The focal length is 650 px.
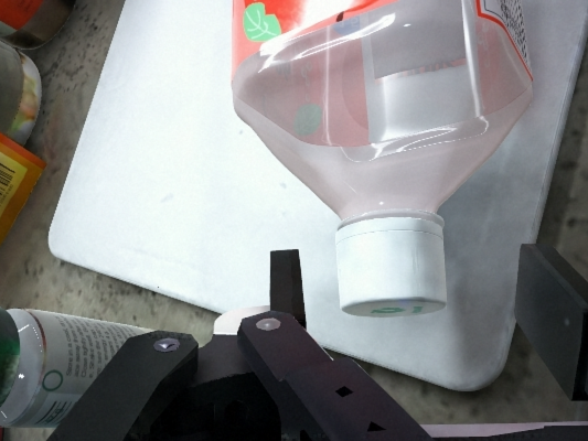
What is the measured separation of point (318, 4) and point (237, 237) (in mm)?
122

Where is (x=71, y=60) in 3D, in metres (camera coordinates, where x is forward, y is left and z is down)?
(0.394, 0.136, -0.098)

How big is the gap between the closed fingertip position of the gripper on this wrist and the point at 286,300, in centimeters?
4.6

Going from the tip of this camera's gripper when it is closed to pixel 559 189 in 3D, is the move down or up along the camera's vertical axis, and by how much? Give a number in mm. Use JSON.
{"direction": "up", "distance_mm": 26}

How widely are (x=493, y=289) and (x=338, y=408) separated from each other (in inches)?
5.61

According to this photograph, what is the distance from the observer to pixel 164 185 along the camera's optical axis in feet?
1.026

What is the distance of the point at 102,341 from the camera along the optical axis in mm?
239

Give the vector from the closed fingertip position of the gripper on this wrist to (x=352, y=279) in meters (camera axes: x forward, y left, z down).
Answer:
(0.014, 0.012, 0.002)

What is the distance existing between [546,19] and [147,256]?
19.7 cm

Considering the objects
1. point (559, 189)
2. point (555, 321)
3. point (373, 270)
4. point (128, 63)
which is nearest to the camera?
point (555, 321)

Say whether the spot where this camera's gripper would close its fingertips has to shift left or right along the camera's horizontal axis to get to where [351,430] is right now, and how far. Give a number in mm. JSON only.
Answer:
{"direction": "left", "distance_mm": 21}

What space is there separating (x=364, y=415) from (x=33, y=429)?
29.3 centimetres

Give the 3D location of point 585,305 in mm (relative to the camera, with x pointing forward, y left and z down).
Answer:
(131, -58, 17)

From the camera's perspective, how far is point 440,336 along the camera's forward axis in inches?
8.81

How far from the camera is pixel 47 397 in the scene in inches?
8.50

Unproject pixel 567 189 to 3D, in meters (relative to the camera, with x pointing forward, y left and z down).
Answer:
(0.222, -0.093, -0.011)

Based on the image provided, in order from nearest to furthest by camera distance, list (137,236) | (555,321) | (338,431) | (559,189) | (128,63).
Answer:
(338,431), (555,321), (559,189), (137,236), (128,63)

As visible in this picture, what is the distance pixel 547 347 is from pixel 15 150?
1.029 feet

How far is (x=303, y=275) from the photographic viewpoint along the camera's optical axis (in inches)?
10.19

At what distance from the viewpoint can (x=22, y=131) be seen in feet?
1.275

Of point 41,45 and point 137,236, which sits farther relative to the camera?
point 41,45

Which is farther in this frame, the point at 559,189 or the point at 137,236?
the point at 137,236

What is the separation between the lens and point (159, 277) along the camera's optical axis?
0.300 m

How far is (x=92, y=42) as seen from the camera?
38.8cm

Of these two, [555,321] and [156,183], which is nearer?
[555,321]

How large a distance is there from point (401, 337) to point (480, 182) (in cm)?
6.2

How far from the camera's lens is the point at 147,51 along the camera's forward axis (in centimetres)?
34.5
